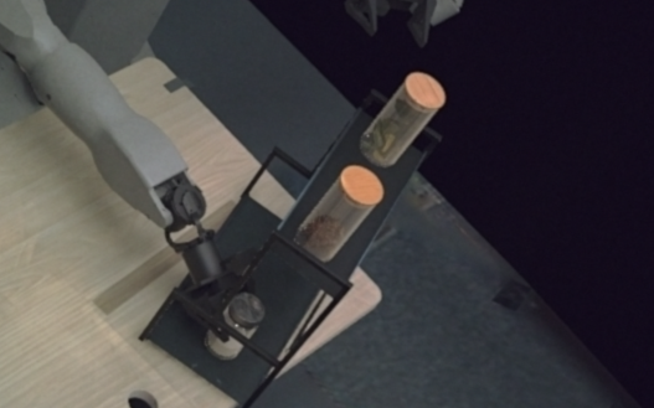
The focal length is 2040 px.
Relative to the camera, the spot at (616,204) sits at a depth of 14.1 ft.
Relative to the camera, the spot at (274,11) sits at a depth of 15.6 ft.
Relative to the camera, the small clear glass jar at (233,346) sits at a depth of 10.4 ft.
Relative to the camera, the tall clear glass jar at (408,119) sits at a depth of 10.2 ft.
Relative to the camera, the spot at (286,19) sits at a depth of 15.6 ft.
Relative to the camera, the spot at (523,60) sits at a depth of 14.4 ft.
